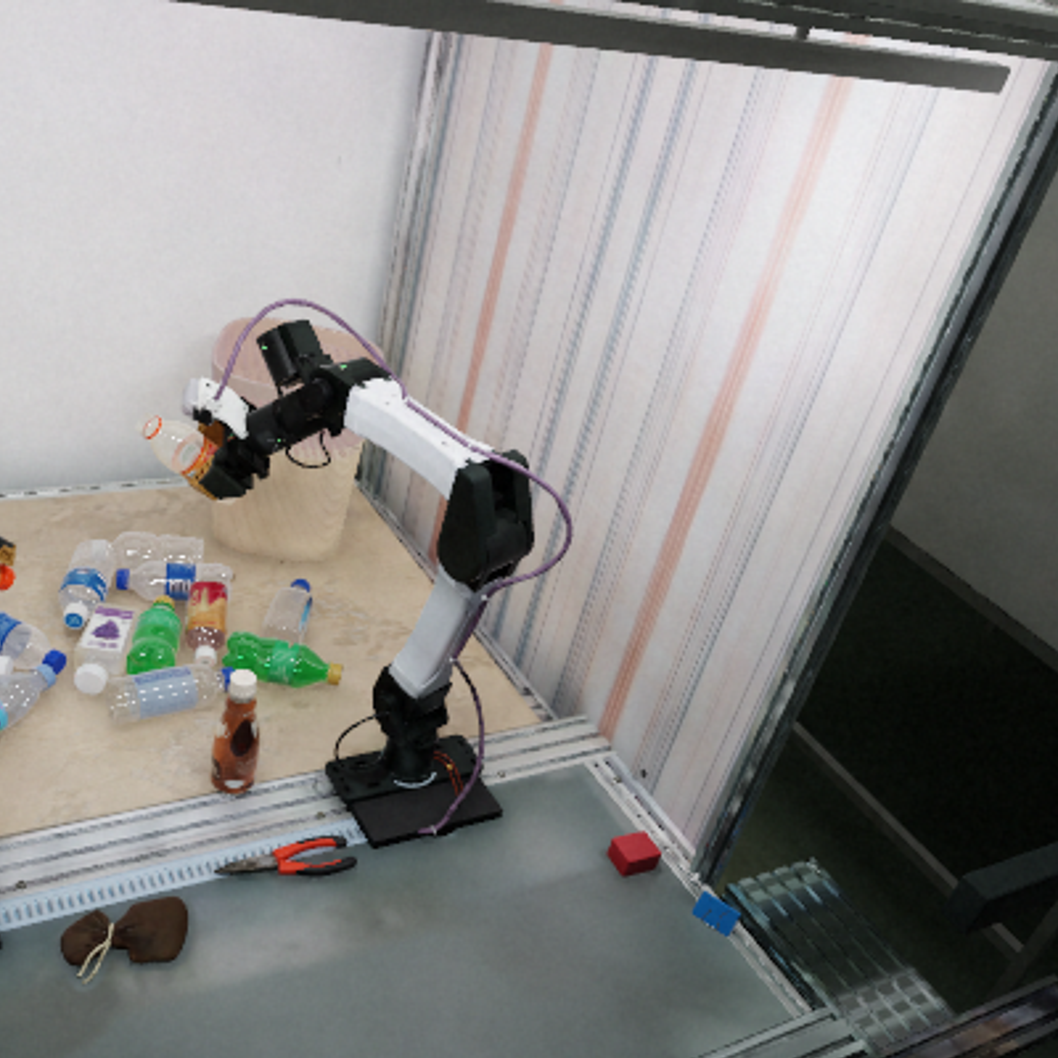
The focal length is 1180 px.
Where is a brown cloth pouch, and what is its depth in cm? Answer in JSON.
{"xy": [165, 929], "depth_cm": 124.6}
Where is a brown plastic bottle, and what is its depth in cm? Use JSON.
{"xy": [231, 747], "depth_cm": 139.3}
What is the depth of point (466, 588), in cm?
127.9
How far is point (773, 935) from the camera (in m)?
1.422
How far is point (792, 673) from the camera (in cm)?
127.9
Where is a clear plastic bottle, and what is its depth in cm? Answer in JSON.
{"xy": [167, 440], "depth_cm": 140.5}
